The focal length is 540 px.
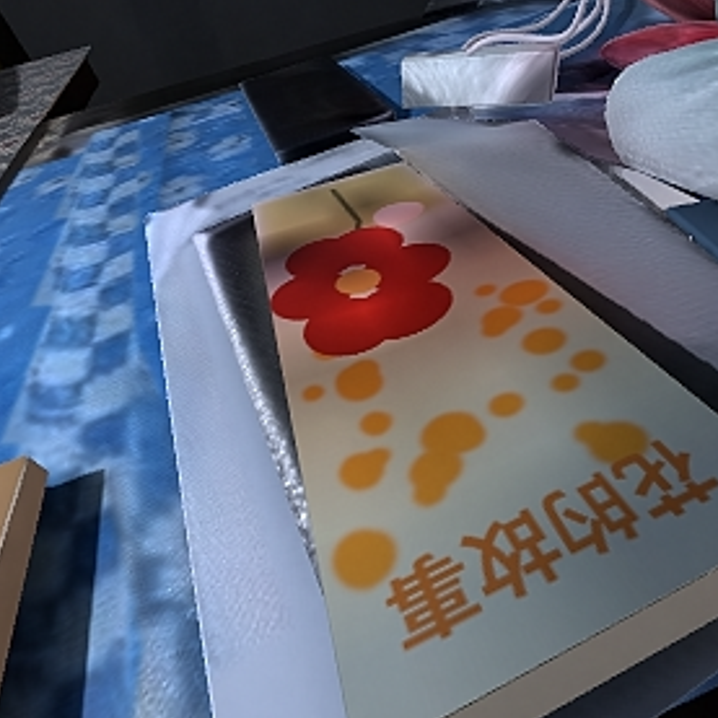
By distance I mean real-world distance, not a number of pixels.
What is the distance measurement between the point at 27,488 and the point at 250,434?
63 millimetres

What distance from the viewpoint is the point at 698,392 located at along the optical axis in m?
0.117

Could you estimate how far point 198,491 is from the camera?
0.513 feet

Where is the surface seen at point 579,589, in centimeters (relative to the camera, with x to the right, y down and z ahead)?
(3.3, 3.4, 7.3)

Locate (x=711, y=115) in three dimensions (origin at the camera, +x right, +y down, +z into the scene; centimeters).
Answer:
(11.8, -7.8, 16.4)

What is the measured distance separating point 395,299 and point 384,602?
8.4 centimetres

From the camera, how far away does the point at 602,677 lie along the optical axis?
3.35 inches

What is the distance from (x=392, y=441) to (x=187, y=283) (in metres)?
0.156

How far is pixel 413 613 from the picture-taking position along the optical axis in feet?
0.257

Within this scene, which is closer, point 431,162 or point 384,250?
point 384,250

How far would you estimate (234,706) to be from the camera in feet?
0.372

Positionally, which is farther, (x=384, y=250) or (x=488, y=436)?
(x=384, y=250)

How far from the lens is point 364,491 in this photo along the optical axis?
0.099m

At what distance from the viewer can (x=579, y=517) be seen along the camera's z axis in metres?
0.081

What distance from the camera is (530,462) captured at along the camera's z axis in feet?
0.301

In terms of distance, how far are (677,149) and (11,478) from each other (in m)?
0.229
